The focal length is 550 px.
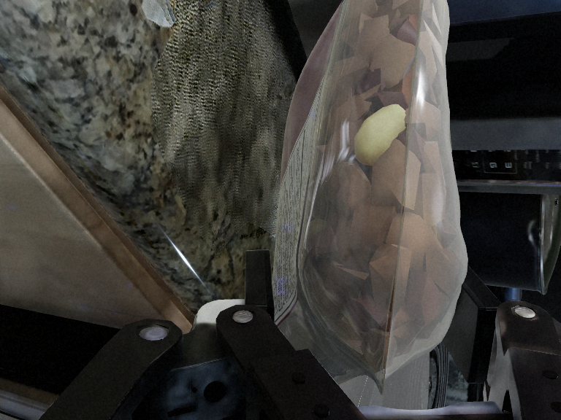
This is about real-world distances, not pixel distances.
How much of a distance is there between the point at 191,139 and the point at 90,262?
17.8 centimetres

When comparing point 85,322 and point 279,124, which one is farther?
point 85,322

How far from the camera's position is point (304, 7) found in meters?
0.360

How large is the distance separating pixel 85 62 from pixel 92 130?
0.032 metres

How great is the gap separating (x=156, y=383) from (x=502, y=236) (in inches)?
21.71

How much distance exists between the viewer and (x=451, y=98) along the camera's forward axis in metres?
0.360

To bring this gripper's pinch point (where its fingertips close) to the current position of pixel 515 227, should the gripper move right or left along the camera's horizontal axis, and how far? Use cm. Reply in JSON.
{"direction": "right", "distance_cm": 22.8}

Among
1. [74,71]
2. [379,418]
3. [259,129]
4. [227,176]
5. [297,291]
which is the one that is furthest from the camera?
[259,129]

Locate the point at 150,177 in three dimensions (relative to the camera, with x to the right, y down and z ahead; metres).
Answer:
(-0.071, -0.018, 0.300)

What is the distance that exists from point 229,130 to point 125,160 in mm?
93

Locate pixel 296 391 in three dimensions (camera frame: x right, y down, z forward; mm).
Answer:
(3, 29, 90)

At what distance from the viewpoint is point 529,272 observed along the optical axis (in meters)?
0.604

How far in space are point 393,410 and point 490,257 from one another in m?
0.558

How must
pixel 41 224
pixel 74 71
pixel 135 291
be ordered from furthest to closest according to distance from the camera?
pixel 135 291
pixel 41 224
pixel 74 71

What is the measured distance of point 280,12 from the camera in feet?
1.355

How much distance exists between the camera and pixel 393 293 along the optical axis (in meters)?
0.129

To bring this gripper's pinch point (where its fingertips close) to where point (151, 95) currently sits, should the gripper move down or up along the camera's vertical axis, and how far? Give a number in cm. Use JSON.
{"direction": "up", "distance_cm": 8.1}

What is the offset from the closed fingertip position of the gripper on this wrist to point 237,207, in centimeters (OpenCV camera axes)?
(-4.9, -2.2, 20.4)

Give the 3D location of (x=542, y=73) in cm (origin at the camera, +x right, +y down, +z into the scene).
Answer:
(15.8, -8.3, 33.6)

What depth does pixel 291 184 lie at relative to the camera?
20.7 cm

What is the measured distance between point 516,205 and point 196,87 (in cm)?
39.6

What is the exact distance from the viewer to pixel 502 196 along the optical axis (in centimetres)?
59.0

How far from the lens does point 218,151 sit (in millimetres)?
353

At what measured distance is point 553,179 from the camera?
1.418ft

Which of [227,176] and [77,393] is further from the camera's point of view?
[227,176]

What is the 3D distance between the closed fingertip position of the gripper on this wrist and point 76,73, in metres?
0.163

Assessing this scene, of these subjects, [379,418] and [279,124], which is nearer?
[379,418]
